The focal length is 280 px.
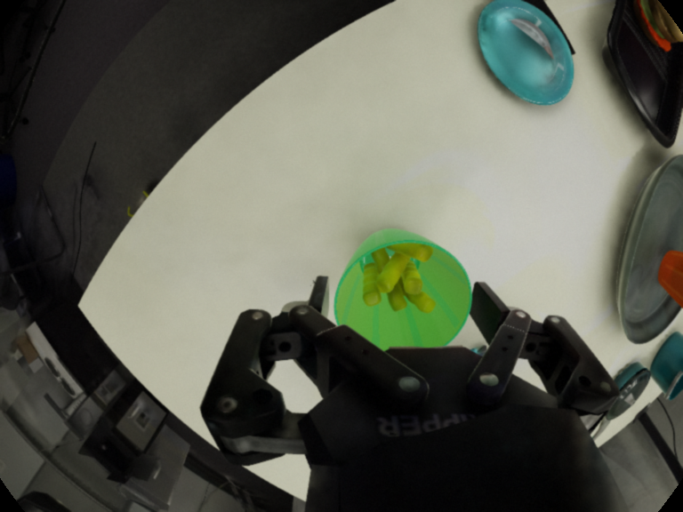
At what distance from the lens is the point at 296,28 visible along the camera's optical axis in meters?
0.770

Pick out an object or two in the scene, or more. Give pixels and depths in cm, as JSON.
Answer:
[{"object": "small teal plate", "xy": [525, 34], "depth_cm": 14.7}]

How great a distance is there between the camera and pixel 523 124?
0.587ft

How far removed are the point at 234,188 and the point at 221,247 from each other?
0.177ft

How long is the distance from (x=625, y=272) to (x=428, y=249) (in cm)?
24.0

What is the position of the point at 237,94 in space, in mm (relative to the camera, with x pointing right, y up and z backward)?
(-380, 592, -864)

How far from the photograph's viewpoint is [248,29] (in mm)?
770

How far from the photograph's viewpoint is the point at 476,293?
0.150 meters

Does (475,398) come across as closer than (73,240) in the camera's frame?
Yes

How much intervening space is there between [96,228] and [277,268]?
1.505 metres

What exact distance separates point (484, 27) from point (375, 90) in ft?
0.348

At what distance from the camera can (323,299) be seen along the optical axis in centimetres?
13.0

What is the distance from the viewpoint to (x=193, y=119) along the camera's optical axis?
89.8cm

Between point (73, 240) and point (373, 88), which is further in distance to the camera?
point (73, 240)

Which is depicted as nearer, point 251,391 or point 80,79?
point 251,391

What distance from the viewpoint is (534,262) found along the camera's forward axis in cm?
21.8

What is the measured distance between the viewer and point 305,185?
0.683 ft

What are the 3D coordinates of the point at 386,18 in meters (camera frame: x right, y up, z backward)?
(0.034, 0.182, -0.159)
